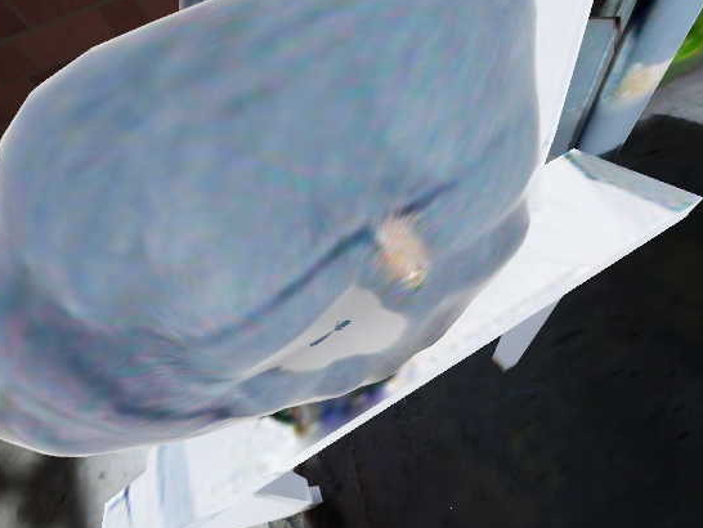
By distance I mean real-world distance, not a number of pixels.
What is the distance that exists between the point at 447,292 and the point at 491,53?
103 millimetres

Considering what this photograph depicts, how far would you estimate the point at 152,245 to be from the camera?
0.066 metres

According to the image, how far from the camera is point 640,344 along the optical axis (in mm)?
654

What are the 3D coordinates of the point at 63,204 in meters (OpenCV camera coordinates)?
(-0.064, -0.013, 0.059)

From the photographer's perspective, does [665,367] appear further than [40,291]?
Yes

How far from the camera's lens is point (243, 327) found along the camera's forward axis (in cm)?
7.4

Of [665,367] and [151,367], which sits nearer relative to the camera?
[151,367]

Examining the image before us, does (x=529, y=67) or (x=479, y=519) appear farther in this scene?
(x=479, y=519)

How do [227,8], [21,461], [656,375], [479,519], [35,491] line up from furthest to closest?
1. [21,461]
2. [35,491]
3. [656,375]
4. [479,519]
5. [227,8]

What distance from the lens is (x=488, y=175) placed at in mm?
100

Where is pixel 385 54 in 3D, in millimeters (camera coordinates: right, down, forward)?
(9, -53, 65)

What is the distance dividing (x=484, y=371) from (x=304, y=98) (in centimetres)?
81.2

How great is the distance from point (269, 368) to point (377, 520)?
709 millimetres

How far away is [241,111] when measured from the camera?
0.063m

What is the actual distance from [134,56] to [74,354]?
8.3cm

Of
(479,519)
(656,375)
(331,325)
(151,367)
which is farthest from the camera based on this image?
(656,375)

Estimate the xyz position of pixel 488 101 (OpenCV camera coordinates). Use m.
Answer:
(0.045, -0.053, 0.083)

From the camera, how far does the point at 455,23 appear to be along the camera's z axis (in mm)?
73

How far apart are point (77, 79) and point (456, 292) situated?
0.164m

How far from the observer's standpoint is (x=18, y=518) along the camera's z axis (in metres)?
0.811

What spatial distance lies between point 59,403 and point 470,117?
0.519 ft

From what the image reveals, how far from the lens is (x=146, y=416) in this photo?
0.322ft

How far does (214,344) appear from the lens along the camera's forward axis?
0.255ft
